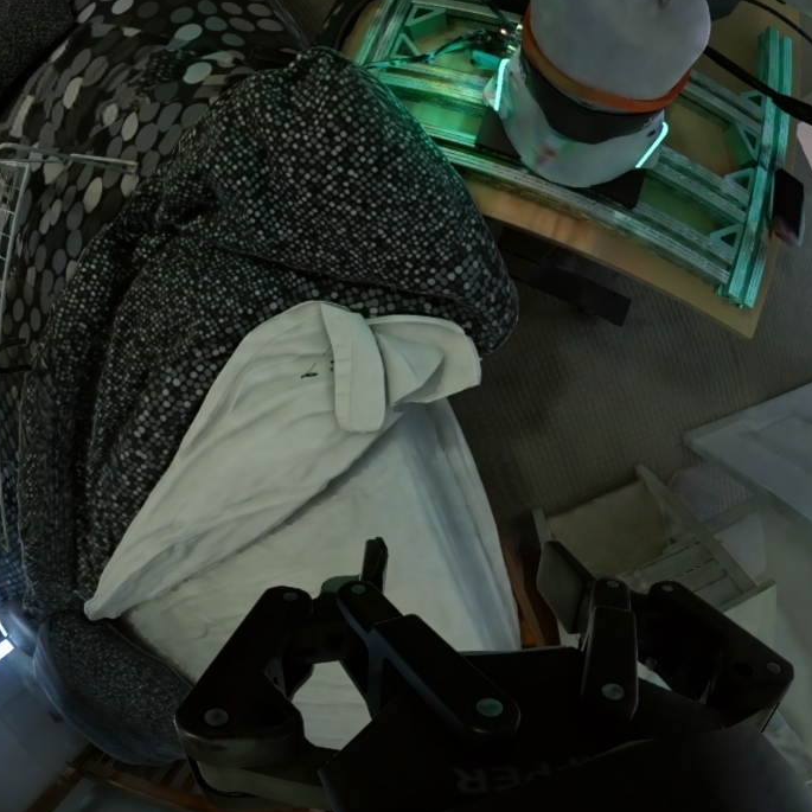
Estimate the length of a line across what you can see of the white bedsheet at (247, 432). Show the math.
Physical size ≈ 17.3 cm
Edge pixels: (213, 383), (299, 506)
Apparent size = √((299 − 213)² + (506 − 383)²) = 150 px
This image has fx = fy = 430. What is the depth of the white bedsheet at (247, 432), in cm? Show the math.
Depth = focal length × physical size / apparent size = 430 × 17.3 / 150 = 49.6 cm
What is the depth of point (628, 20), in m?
0.12
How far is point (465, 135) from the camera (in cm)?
35.7
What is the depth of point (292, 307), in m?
0.44
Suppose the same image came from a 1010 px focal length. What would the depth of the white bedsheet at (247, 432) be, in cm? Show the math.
Depth = focal length × physical size / apparent size = 1010 × 17.3 / 150 = 116.5 cm
